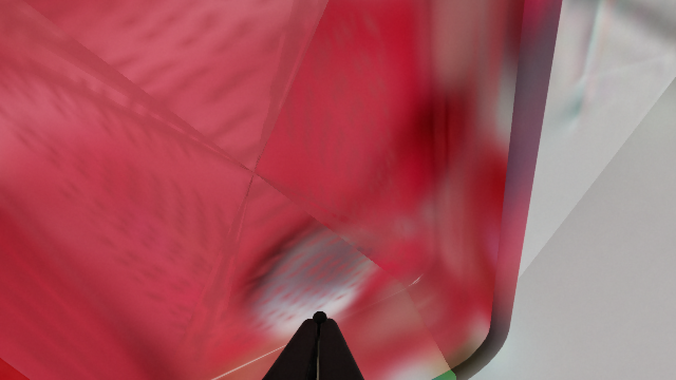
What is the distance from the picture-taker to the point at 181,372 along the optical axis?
27.4 cm

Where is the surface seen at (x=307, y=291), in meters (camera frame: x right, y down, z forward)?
(-0.019, 0.065, 0.279)

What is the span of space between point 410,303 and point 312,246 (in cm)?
9.7

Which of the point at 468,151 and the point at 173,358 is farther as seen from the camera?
the point at 173,358

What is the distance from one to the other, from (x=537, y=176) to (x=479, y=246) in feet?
0.372

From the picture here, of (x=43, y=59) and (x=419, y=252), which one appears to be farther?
(x=419, y=252)

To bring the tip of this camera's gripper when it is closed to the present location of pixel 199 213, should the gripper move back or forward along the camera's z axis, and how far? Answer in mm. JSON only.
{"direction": "forward", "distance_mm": 104}

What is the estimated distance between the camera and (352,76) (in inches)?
8.02

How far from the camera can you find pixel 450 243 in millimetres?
276

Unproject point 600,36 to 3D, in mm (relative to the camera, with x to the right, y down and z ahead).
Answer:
(160, -93, 266)

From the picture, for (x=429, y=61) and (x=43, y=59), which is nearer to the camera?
(x=43, y=59)

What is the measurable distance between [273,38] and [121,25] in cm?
5.6

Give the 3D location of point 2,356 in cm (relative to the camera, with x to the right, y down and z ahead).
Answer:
(-10.9, 5.4, 14.2)

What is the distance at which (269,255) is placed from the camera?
0.814 ft

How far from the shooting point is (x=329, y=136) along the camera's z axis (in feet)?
0.714

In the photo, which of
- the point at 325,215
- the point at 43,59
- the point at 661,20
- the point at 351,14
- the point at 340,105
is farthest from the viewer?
the point at 661,20

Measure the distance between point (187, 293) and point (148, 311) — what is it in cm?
2.2

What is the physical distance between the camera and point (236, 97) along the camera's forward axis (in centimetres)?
18.7

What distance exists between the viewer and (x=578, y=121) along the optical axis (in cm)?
30.5

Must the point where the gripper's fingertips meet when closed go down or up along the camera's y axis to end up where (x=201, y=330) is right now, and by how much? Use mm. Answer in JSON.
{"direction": "down", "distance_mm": 47}

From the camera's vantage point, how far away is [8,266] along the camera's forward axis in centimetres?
16.3

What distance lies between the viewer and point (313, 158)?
0.222 m

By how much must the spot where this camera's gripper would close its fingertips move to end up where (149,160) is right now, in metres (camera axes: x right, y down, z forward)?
(-0.076, -0.050, 0.078)

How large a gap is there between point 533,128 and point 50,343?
20.9 centimetres

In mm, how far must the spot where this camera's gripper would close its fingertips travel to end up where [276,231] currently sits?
134

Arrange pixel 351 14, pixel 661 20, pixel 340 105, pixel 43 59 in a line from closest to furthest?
pixel 43 59 → pixel 351 14 → pixel 340 105 → pixel 661 20

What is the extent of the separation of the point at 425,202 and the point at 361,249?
0.050m
